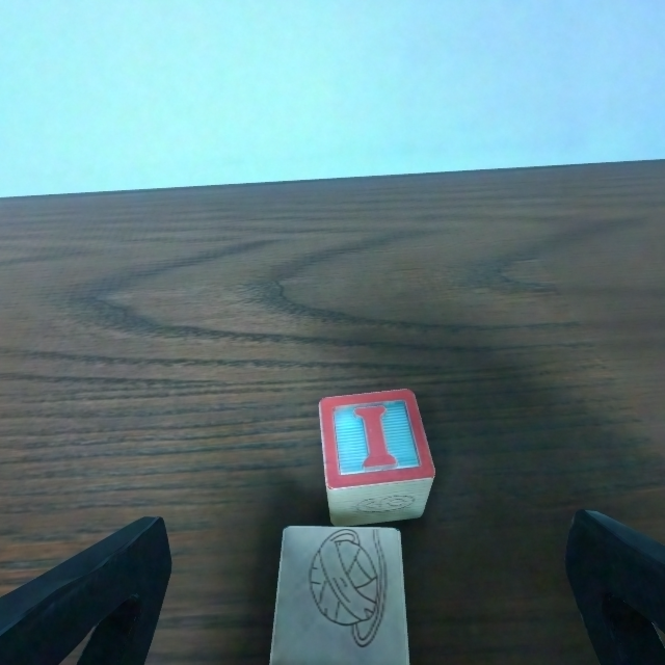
closest to lens, the spot at pixel (467, 125) or the spot at pixel (311, 464): spot at pixel (311, 464)
deeper of the spot at pixel (454, 208) and the spot at pixel (165, 371): spot at pixel (454, 208)
the spot at pixel (502, 420) range from camera (cm): 16
